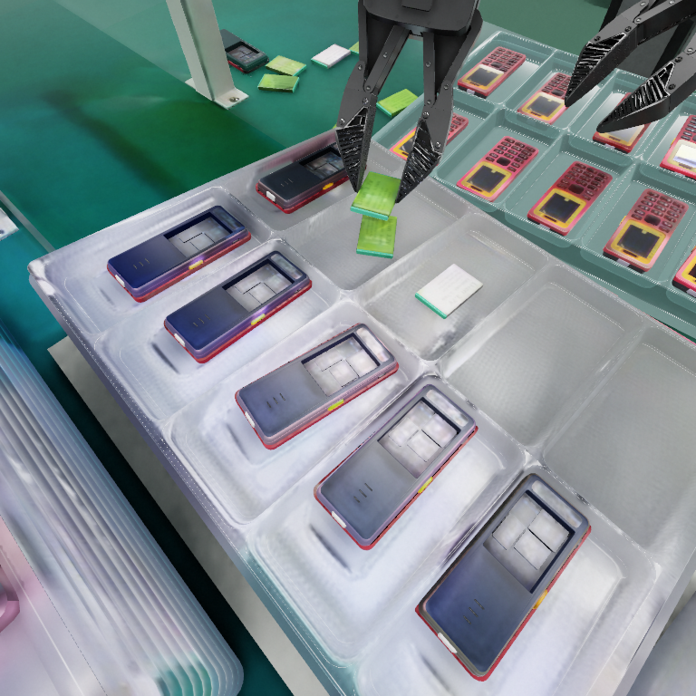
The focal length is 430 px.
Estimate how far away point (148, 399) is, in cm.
31.5
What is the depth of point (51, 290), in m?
0.339
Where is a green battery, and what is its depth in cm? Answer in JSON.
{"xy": [384, 188], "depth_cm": 39.6}
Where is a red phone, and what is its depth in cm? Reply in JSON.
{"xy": [492, 176], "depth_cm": 51.8}
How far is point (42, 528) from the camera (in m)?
0.211
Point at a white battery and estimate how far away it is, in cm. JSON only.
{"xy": [448, 289], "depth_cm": 38.5}
